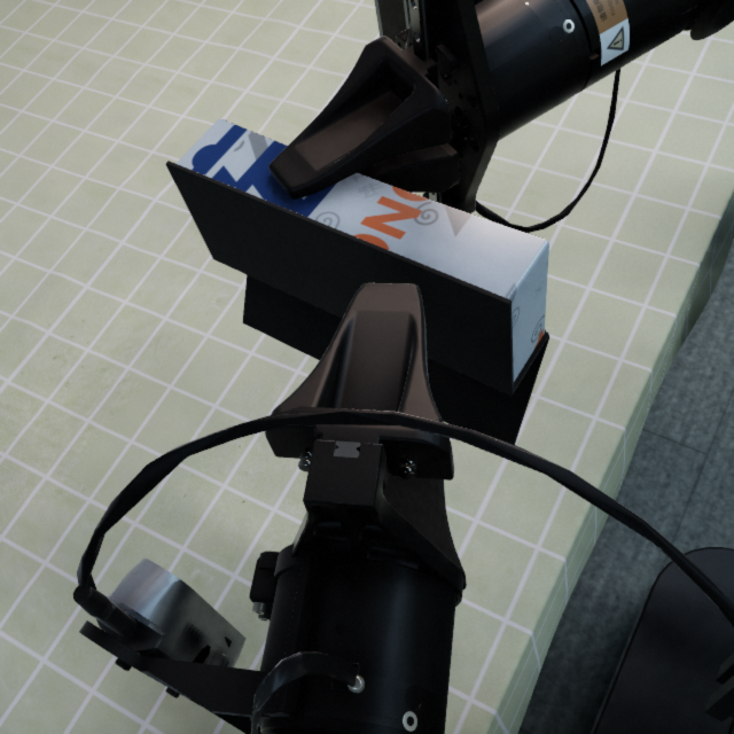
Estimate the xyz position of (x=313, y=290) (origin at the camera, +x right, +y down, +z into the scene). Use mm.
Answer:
(-24, -35, 380)

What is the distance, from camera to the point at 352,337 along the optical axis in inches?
10.81

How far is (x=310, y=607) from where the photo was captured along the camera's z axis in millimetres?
255

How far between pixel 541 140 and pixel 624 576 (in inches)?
30.38

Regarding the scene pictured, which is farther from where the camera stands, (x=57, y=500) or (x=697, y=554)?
(x=697, y=554)

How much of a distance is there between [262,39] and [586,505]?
0.534m

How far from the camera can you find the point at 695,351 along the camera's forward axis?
4.555ft

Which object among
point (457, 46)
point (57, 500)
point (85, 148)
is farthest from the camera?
point (85, 148)

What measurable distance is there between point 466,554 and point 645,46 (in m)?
0.290

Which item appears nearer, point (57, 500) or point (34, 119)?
point (57, 500)

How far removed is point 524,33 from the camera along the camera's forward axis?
0.343 metres

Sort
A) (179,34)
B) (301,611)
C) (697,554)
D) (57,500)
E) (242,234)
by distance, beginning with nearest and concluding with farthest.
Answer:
1. (301,611)
2. (242,234)
3. (57,500)
4. (179,34)
5. (697,554)

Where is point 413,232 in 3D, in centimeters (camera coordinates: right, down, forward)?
(1.8, -5.3, 32.4)

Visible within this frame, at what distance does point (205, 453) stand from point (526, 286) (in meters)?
0.309

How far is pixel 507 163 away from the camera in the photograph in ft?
2.144

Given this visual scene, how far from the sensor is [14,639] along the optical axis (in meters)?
0.505

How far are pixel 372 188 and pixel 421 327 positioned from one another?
0.092 metres

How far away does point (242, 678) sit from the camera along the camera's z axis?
25.1cm

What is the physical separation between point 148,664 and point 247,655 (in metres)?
0.236

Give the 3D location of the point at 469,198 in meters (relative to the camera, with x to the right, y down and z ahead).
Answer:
(0.051, -0.083, 0.410)

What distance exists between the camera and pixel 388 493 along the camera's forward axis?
352mm

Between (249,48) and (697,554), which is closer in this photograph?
(249,48)

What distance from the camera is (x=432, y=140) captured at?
34.2cm
